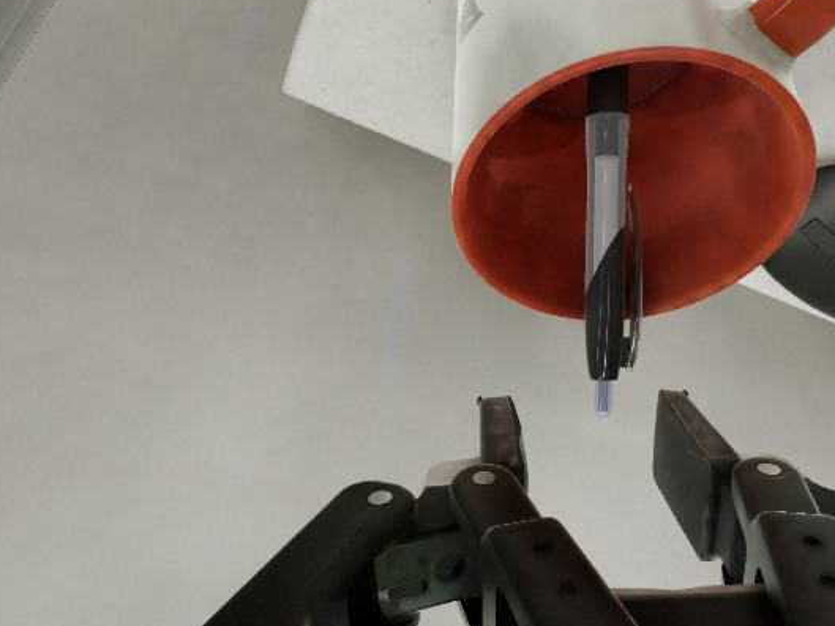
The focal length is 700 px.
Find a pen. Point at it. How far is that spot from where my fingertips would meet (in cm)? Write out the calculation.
Where the fingertips would meet: at (582, 432), depth ≈ 17.3 cm
Pen: at (605, 339), depth ≈ 18.5 cm
Ahead = object depth - fingertip depth = 18.5 - 17.3 = 1.2 cm
Right of the fingertips ≈ 0.8 cm
Down from the fingertips ≈ -2.3 cm
Distance = √(ahead² + right² + down²) = √(1.2² + 0.8² + (-2.3)²) = 2.7 cm
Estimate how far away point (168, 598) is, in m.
0.213
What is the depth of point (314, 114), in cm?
35.5
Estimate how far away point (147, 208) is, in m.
0.280
